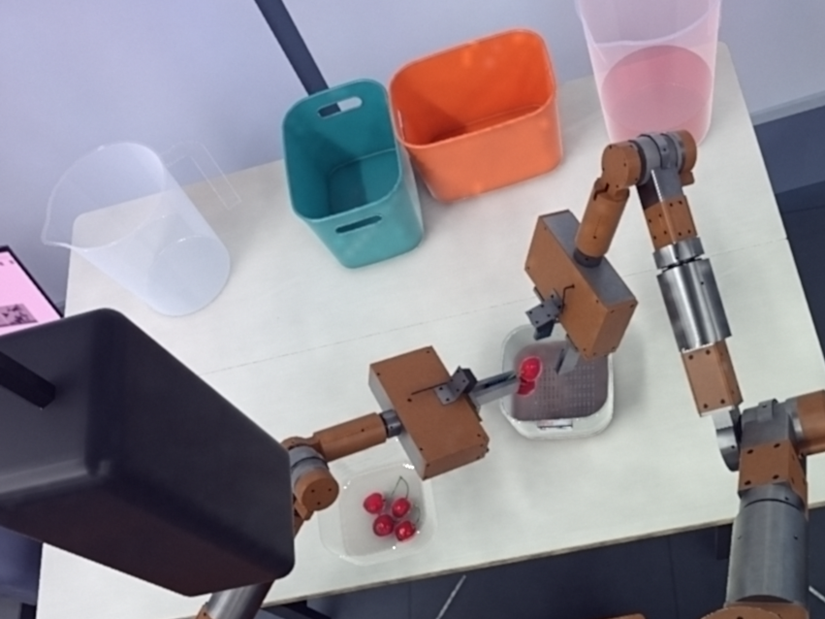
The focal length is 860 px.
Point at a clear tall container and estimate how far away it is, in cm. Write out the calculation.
Position in the image: (147, 238)
Endpoints: (113, 279), (195, 141)
Apparent size = sqrt((195 - 113)^2 + (279 - 141)^2) = 161 px
Physical size: about 24.4 cm
Depth = focal length * physical size / apparent size = 860 * 24.4 / 161 = 130.3 cm
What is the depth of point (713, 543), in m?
1.883
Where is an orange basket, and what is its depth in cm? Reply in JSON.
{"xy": [510, 116], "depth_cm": 144.4}
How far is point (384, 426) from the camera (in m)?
1.033
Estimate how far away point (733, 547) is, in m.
0.758
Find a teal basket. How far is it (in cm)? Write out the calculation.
Position in the image: (357, 214)
Endpoints: (322, 91), (374, 263)
Apparent size = sqrt((374 - 322)^2 + (263 - 91)^2) = 180 px
Physical size: about 28.2 cm
Depth = focal length * physical size / apparent size = 860 * 28.2 / 180 = 134.7 cm
